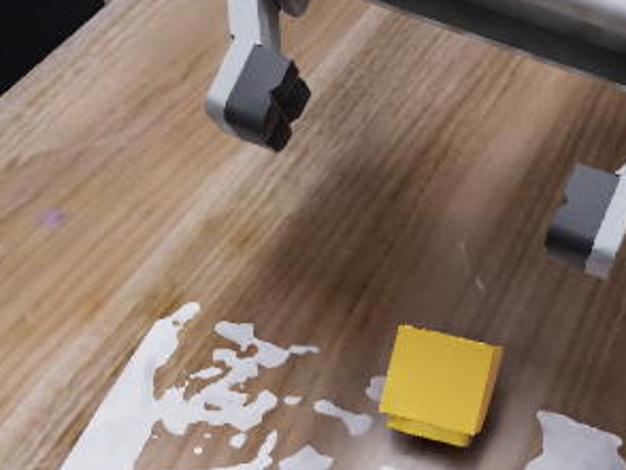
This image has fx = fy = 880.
Tell me how far into the scene point (505,232) sits, measured from the camera.
=> 339 mm
Tell me how far into the scene point (269,428) sits, measured from the camera.
=> 298 mm
Tell me how far into the scene point (520,330) sits, measured from the camera.
=> 312 mm
Tell me how far into the scene point (248,173) sits, measured from the camera.
=> 369 mm
Tell me how far into the scene point (580,426) sits, measured from the camera.
=> 282 mm
Tell me how far into the scene point (265,196) sits, measured from the camera.
=> 360 mm
dist point (248,173) to point (505,232)?
=> 108 mm
Range to point (335,75)?
=> 400 mm
